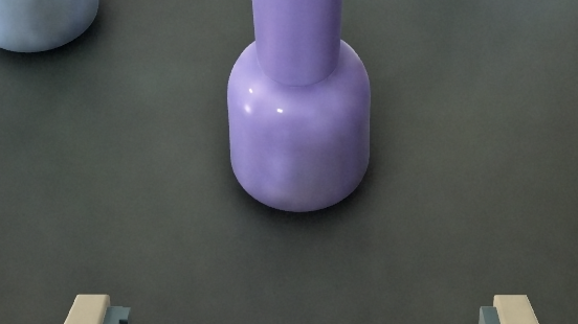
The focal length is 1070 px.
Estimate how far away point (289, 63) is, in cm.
20.3
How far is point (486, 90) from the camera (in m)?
0.251
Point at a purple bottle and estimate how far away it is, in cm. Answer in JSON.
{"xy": [280, 158], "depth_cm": 21.3}
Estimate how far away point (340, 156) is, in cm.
21.6
